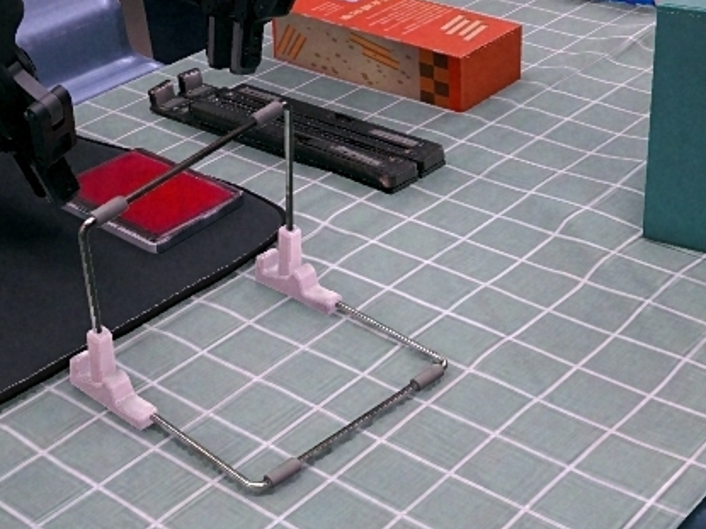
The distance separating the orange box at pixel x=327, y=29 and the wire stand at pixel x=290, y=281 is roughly 0.36 m.
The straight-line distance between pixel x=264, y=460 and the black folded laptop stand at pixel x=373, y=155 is 0.32 m.
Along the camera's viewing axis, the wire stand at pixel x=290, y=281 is 0.78 m out.
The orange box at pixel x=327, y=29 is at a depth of 1.08 m.
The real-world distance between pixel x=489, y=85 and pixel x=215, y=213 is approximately 0.28 m.
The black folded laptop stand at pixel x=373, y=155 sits 0.92 m from the camera.
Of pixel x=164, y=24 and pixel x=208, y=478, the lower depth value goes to pixel x=208, y=478.
